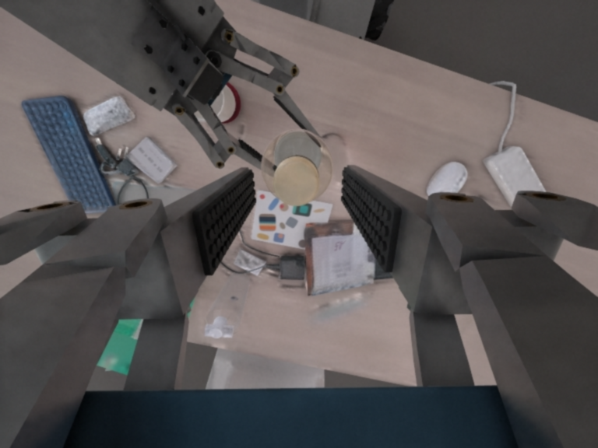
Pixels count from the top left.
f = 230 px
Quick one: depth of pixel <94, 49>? roughly 13.8 cm
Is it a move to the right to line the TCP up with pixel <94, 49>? no
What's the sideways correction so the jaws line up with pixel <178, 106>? left 9.3 cm
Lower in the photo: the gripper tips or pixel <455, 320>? pixel <455, 320>
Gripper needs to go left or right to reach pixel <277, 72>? left
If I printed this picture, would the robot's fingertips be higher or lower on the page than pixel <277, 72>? lower
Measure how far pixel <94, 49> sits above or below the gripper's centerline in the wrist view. up 7.5 cm
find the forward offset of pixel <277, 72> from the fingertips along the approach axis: roughly 10.5 cm
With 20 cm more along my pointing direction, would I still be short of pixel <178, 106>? no
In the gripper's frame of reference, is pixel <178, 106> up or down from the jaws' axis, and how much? up 4.7 cm
